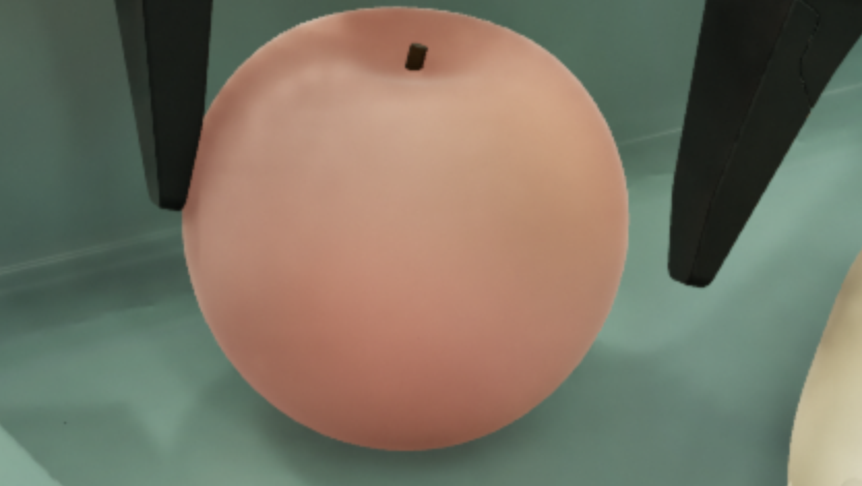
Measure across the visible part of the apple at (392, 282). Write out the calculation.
Real size ≈ 7.1 cm
Edge pixels: (356, 444), (454, 12)
Apparent size = √((454 - 356)² + (444 - 12)²) = 443 px
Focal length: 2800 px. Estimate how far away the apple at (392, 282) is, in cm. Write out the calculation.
Distance from the camera = focal length · real size / apparent size = 2800 · 7.1 / 443 = 44.9 cm
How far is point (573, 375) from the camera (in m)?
0.48
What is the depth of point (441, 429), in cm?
43.9
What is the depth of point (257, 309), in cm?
42.7
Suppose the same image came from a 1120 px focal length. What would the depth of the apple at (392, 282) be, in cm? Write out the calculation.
Distance from the camera = focal length · real size / apparent size = 1120 · 7.1 / 443 = 18.0 cm
